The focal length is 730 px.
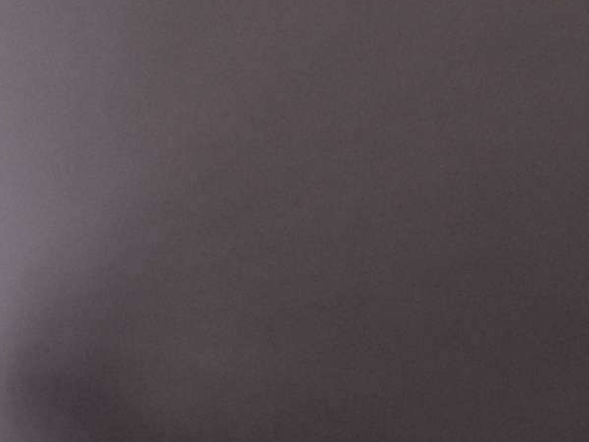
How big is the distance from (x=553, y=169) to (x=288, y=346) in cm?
4.1

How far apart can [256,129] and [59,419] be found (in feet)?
0.146

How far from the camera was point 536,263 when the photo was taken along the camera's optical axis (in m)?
0.092

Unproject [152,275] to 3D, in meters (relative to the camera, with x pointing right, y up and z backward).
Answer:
(-0.018, -0.007, -0.093)

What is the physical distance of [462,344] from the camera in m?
0.092

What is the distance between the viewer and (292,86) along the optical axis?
9.3cm

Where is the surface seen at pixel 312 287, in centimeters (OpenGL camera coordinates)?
(0.2, -0.9, -9.3)

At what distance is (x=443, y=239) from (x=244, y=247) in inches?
1.00

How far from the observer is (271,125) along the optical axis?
93mm

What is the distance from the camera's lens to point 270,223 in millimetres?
93

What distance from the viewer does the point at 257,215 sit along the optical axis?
0.305 ft

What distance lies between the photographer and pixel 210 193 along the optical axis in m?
0.093

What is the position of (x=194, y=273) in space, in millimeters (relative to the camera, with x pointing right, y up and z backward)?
(-13, -7, -93)

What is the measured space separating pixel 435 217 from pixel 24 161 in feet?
0.174

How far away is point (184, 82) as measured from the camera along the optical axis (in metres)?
0.094

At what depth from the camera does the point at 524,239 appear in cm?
9.2
